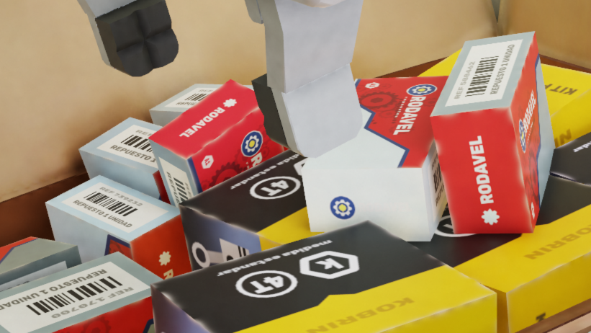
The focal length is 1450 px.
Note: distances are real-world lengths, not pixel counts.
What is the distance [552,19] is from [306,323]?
0.33 meters

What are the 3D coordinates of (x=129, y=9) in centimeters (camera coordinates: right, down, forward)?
(-4.5, -4.3, 39.8)

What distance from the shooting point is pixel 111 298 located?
45.7 centimetres

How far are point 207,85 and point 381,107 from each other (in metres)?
0.14

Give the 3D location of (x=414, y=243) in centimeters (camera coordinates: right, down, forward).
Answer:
(3.5, 2.3, 42.8)

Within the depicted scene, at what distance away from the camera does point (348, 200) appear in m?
0.43

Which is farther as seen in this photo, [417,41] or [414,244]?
[417,41]

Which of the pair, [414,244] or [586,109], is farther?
[586,109]

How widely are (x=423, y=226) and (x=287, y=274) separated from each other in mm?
52

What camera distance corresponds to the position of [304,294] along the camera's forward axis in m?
0.38

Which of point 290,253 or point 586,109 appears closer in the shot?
point 290,253

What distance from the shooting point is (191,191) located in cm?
49.4

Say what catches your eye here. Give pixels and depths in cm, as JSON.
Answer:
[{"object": "small red box", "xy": [504, 109], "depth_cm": 41.3}]

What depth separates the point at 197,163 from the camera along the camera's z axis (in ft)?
1.60

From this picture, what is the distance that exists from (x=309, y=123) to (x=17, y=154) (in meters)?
0.26

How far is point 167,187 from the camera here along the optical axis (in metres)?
0.51

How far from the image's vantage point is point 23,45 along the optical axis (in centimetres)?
55.7

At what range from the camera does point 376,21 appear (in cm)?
65.7
